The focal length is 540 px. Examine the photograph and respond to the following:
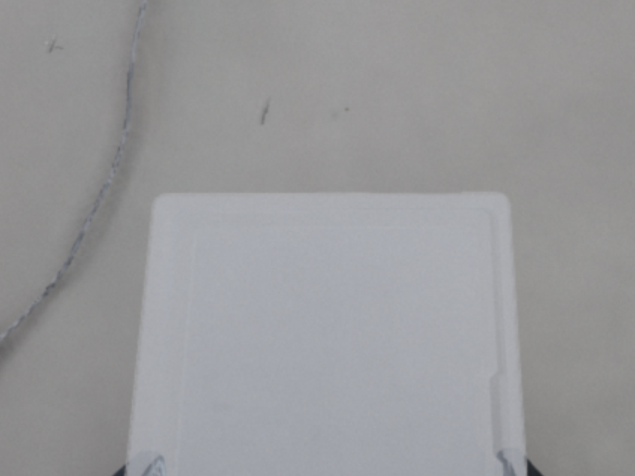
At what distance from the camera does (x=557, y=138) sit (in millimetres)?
235

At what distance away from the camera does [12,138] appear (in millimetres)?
250

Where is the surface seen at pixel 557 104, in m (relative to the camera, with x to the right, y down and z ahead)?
(0.112, -0.062, 0.240)

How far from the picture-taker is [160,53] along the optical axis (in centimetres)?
25.8

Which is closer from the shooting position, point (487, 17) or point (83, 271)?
point (83, 271)

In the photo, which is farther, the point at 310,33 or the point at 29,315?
the point at 310,33

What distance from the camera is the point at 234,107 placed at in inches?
9.77

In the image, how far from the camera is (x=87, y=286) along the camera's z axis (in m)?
0.230

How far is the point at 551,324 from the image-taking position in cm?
21.4

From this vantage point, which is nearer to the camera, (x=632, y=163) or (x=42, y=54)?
(x=632, y=163)

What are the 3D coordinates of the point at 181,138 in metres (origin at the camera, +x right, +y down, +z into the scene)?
(-0.060, -0.045, 0.245)

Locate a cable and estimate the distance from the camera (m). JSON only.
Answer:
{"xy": [14, 325], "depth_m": 0.223}

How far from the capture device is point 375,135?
241 millimetres

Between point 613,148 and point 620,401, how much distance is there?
11.0 cm

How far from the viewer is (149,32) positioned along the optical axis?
0.857ft

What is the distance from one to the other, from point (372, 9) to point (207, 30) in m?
0.079

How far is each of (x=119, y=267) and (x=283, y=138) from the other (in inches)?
3.50

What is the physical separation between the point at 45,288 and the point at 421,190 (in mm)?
162
